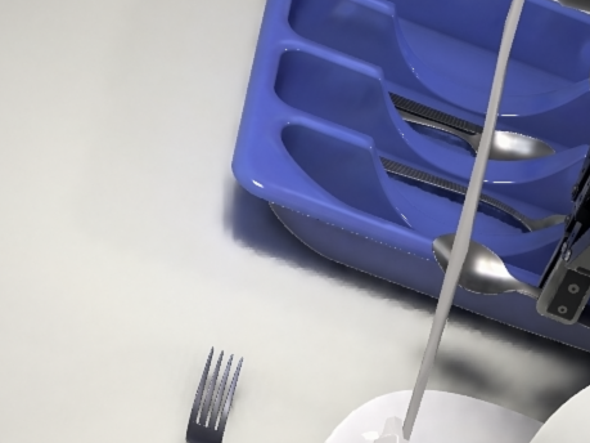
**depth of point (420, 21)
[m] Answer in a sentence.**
The z-distance from the camera to point (420, 21) is 1.94m.

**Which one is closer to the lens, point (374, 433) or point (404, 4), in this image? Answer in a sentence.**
Of point (374, 433) and point (404, 4), nearest the camera position is point (374, 433).

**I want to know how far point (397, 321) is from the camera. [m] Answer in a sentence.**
The distance from the camera to point (397, 321) is 1.72m.

